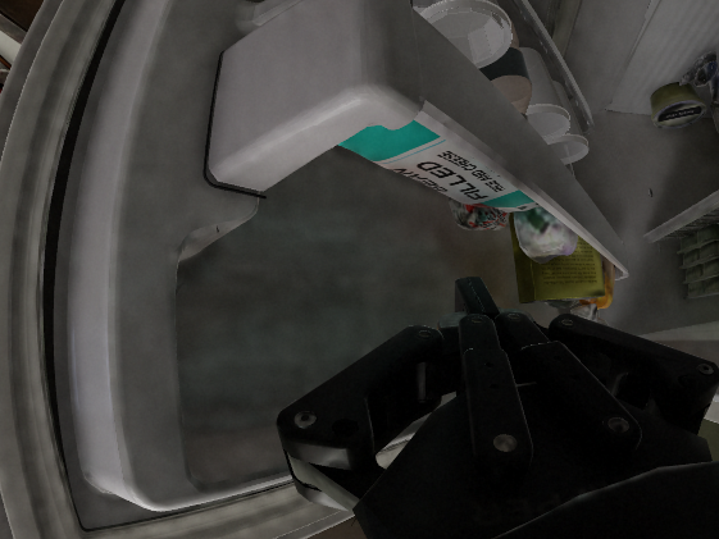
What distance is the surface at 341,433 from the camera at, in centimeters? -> 7.9 cm
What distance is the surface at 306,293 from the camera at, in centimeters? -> 21.9 cm
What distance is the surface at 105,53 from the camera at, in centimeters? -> 13.6 cm
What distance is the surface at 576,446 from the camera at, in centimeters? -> 6.9 cm
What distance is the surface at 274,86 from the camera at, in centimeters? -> 10.3 cm
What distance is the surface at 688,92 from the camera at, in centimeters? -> 47.0 cm
